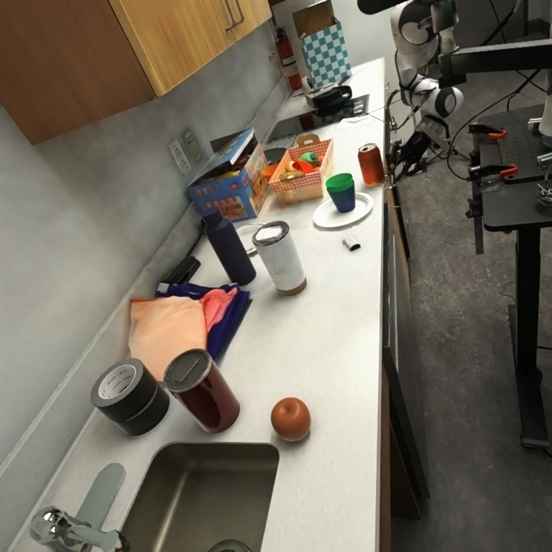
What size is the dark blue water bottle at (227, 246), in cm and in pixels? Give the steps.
Actual span ≈ 22.2 cm
Endpoints: (208, 207), (246, 284)
Apparent span = √((246 - 208)² + (284 - 207)²) = 86 px
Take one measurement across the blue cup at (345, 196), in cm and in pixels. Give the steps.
Actual span ≈ 6.5 cm
Endpoints: (332, 201), (355, 194)
Apparent span = √((355 - 332)² + (201 - 194)²) = 24 px
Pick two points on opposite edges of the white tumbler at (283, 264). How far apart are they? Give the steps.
Actual span ≈ 7.8 cm
Endpoints: (268, 271), (299, 257)
Apparent span = √((299 - 268)² + (271 - 257)²) = 34 px
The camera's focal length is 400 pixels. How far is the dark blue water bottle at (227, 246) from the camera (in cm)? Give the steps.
Depth = focal length · actual span / apparent span = 400 · 22.2 / 86 = 103.3 cm
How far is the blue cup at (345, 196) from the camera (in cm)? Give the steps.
Depth = focal length · actual span / apparent span = 400 · 6.5 / 24 = 108.3 cm
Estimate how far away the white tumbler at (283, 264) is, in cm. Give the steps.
Depth = focal length · actual span / apparent span = 400 · 7.8 / 34 = 91.8 cm
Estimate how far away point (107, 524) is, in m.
0.649
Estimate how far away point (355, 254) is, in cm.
98.4
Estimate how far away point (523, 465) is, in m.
1.273
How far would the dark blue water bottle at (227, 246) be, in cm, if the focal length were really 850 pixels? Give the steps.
Depth = focal length · actual span / apparent span = 850 · 22.2 / 86 = 219.4 cm
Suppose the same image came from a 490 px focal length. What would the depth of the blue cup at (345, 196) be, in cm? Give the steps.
Depth = focal length · actual span / apparent span = 490 · 6.5 / 24 = 132.7 cm
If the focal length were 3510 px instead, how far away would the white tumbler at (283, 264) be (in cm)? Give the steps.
Depth = focal length · actual span / apparent span = 3510 · 7.8 / 34 = 805.2 cm
